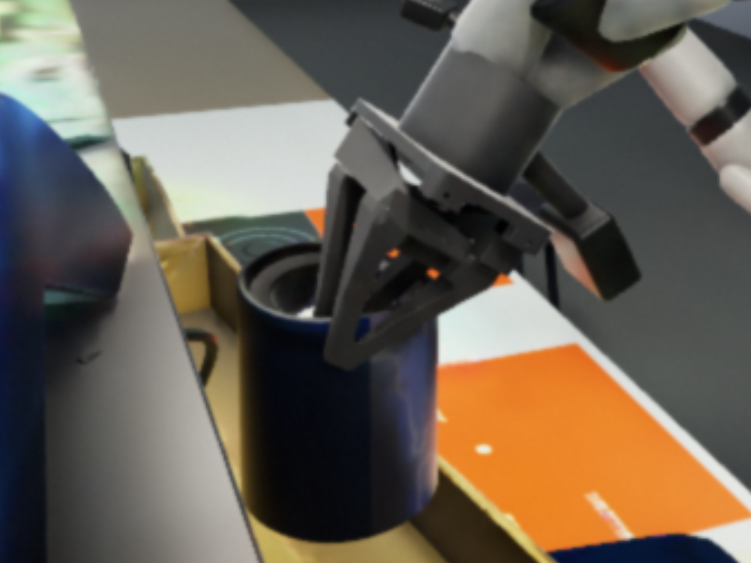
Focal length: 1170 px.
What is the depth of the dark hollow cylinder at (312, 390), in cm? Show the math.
True size ≈ 9.2 cm
Edges: (239, 390), (437, 390)
Apparent size = 437 - 239 = 198 px
Distance = focal length · true size / apparent size = 1170 · 9.2 / 198 = 54.4 cm
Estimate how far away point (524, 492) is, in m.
0.96
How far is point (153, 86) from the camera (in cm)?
210.2
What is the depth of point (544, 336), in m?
1.23
